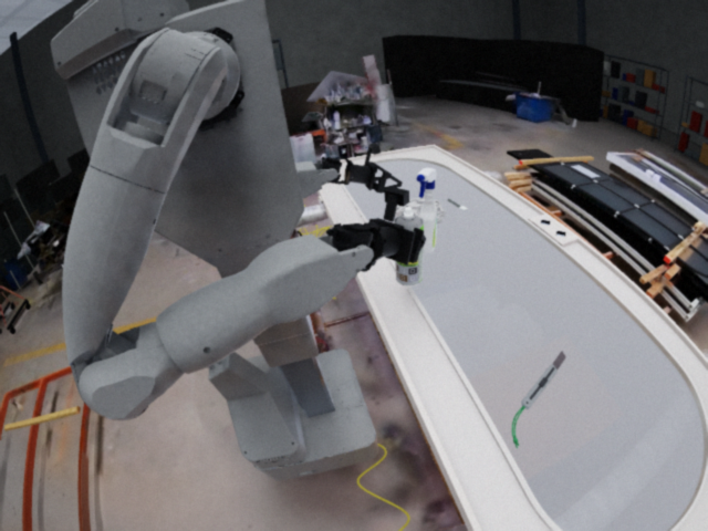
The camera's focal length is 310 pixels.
> Say how far the surface at 513,204 is from the surface at 193,97. Tell me briefly.
The surface at 193,97 lies at a distance from the surface at 513,204 of about 114.3 cm.
> At what distance from the camera does the surface at 294,175 appear? Tell me briefly.
From where the picture was taken, the surface at 294,175 is about 54.6 cm away.
> Depth of the stacked black panels at pixel 668,258 from the viewer? Tell me briefly.
Measured from the camera, the stacked black panels at pixel 668,258 is 115.7 cm away.
